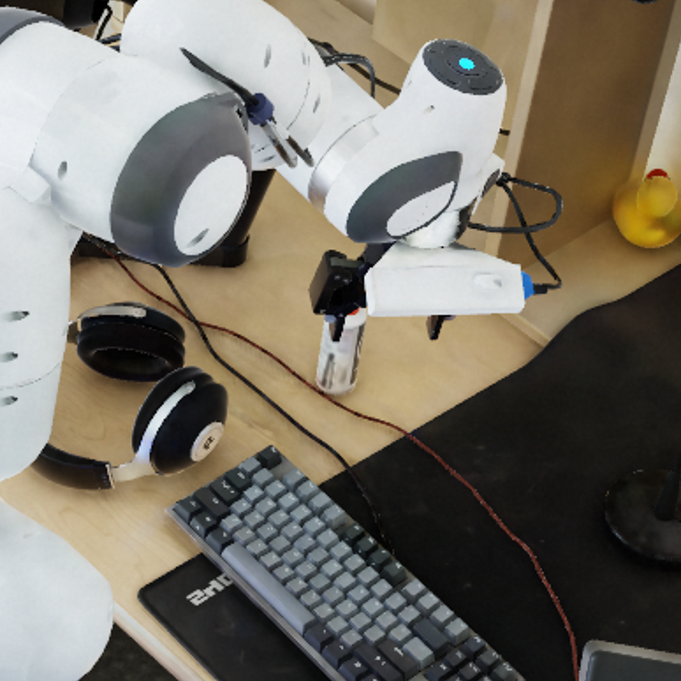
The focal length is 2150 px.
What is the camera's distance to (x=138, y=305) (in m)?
2.123

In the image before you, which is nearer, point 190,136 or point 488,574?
point 190,136

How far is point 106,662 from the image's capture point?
2866 millimetres

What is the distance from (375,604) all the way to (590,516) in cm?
27.2

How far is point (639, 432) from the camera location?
7.199 ft

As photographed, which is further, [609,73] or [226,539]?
[609,73]

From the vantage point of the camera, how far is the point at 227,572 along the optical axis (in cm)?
198.6

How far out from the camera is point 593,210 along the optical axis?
2.389m

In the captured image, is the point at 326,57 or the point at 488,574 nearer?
the point at 326,57

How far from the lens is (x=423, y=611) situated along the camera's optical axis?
1958 mm

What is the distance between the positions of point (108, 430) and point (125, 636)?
32.98 inches

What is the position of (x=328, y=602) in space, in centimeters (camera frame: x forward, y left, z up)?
(196.0, 1.1, -24.0)

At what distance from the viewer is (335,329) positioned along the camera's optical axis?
1946 millimetres

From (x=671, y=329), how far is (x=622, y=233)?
0.151 metres

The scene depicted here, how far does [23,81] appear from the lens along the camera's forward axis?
133.9 cm

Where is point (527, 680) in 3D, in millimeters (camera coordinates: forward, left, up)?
(1952, -170, -310)

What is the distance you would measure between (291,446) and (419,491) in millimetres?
138
